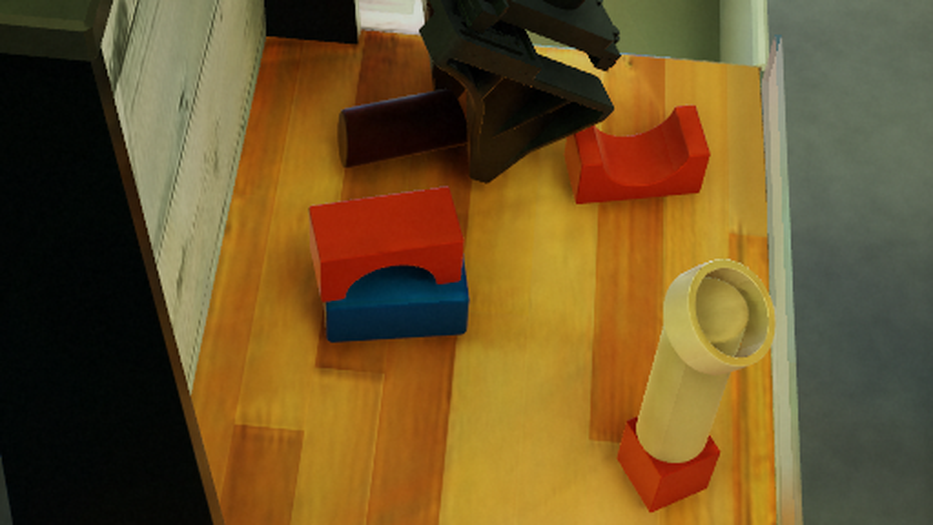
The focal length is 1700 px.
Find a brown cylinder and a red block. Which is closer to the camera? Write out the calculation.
Brown cylinder: pixel (429, 121), depth ≈ 78.4 cm
Red block: pixel (390, 221), depth ≈ 70.6 cm
Comparison: 70.6 < 78.4
Answer: red block
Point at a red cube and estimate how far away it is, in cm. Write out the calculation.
Position in the image: (669, 485)
Endpoints: (616, 458), (710, 479)
Size in pixels = √((710 - 616)² + (479 - 458)²) = 96 px
True size ≈ 4.0 cm
Distance = focal length × true size / size in pixels = 1700 × 4.0 / 96 = 70.8 cm
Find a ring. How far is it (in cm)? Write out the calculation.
Position in the image: (757, 330)
Endpoints: (698, 266), (739, 368)
Size in pixels = √((739 - 698)² + (368 - 266)²) = 110 px
True size ≈ 3.9 cm
Distance = focal length × true size / size in pixels = 1700 × 3.9 / 110 = 60.3 cm
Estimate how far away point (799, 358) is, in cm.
139.5
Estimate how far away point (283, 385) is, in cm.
72.6
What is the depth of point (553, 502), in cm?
70.1
